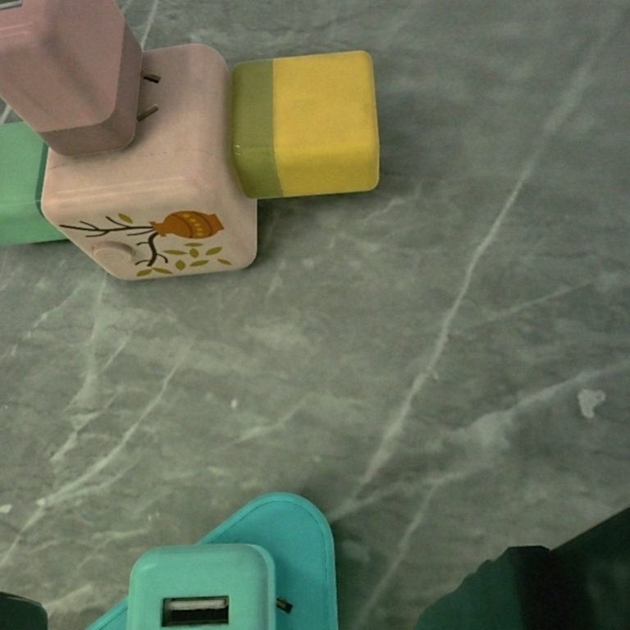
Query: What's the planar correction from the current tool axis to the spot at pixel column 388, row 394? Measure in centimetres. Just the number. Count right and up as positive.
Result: +3.5, -1.3
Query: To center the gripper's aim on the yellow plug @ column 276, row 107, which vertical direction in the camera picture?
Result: up
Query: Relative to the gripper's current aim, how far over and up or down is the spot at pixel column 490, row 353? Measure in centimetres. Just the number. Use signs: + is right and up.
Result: +6.9, +0.0
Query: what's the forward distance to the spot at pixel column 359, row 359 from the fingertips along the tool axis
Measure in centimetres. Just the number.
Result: 13.1
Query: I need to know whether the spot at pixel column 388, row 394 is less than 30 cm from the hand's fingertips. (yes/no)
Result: Yes.
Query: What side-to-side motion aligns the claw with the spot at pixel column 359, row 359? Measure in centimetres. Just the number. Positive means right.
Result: +2.6
